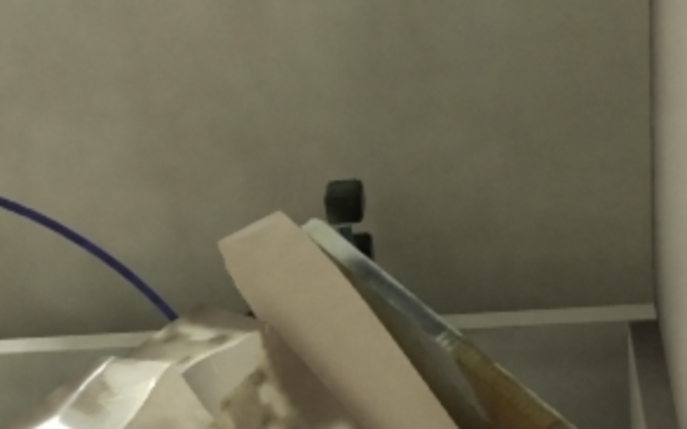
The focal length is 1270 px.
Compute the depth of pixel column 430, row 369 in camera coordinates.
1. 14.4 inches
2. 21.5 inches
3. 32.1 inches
1
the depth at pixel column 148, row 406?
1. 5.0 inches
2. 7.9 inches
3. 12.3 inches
3
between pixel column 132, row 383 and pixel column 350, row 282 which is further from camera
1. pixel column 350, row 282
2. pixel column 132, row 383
1
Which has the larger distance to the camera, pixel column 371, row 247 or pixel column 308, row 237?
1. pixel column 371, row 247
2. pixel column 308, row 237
1
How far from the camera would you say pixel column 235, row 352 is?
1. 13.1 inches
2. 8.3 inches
1
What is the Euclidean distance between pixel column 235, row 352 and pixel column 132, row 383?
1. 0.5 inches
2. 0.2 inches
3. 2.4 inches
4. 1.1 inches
4
